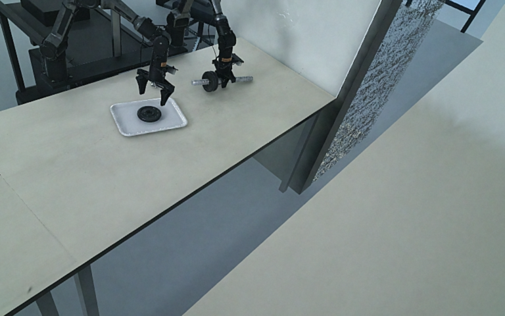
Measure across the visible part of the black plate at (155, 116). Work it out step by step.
Actual span ≈ 9.4 cm
Edge pixels: (136, 114), (161, 114)
Span in the image = 161 - 136 = 25 px
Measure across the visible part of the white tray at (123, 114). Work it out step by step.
Actual span ≈ 26.3 cm
Edge pixels: (115, 121), (180, 110)
Span in the image = √((180 - 115)² + (121 - 110)²) = 66 px
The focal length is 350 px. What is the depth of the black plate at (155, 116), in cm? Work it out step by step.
Depth = focal length · actual span / span in the image = 350 · 9.4 / 25 = 131.6 cm
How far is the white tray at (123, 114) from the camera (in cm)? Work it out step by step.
Depth = focal length · actual span / span in the image = 350 · 26.3 / 66 = 139.5 cm
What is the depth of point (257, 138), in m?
1.473
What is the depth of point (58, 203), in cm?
105.5
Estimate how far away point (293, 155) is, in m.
2.114
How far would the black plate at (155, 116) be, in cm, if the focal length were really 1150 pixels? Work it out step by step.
Depth = focal length · actual span / span in the image = 1150 · 9.4 / 25 = 432.4 cm
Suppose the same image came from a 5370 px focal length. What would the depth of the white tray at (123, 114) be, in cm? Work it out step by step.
Depth = focal length · actual span / span in the image = 5370 · 26.3 / 66 = 2139.9 cm
